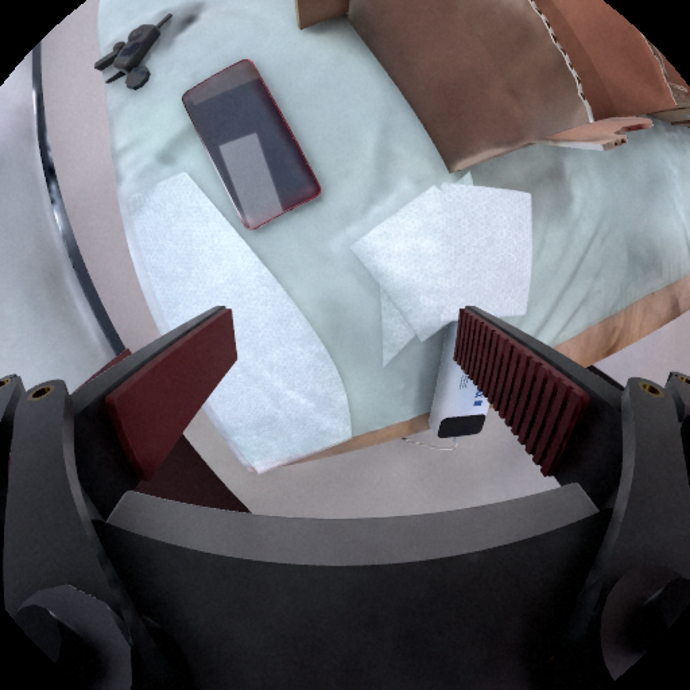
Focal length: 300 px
the black tripod clamp seen at (134, 82) distance from lens: 165 millimetres
range to the smartphone seen at (232, 131): 208 millimetres
the large translucent sheet seen at (206, 263) z-depth: 256 millimetres
larger camera distance the white textured sheet seen at (485, 260) or the spot at pixel (167, 615): the white textured sheet seen at (485, 260)
